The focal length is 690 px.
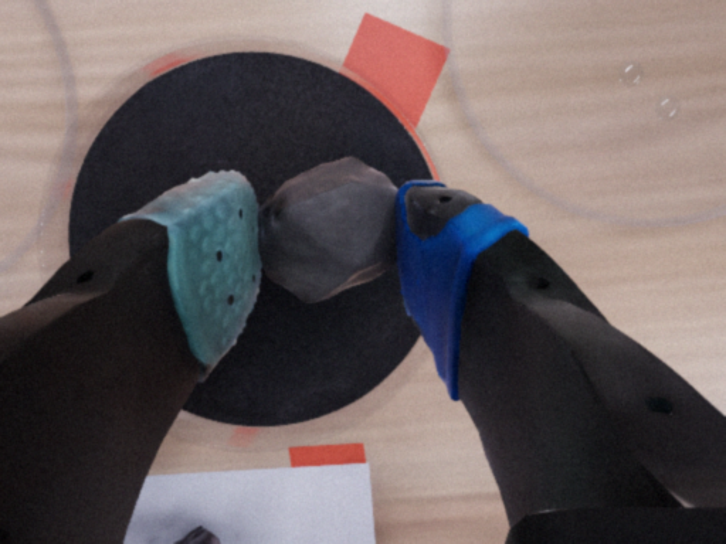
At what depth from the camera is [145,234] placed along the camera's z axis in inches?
3.45

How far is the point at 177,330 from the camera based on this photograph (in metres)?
0.099

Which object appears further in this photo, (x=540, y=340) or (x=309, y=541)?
(x=309, y=541)

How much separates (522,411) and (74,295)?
54 millimetres

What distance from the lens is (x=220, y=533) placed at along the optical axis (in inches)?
6.66

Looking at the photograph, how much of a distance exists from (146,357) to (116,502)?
0.019 metres

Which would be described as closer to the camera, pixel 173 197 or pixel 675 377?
pixel 675 377

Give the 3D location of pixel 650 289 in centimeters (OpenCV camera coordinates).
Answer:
(6.6, 0.4, 15.9)

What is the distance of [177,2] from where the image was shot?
15.1cm

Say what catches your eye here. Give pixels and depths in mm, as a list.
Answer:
- grey mineral (318, 254): 110 mm

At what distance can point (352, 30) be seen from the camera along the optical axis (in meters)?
0.151

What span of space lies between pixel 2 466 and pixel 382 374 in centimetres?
10.5

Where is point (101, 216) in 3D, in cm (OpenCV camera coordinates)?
(-5.9, -1.3, 15.6)

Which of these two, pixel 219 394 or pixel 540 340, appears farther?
pixel 219 394

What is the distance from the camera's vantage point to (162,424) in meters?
0.099

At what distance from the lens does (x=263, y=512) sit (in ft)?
0.550

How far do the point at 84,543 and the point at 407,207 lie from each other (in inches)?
2.40

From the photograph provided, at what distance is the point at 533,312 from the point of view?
75 mm
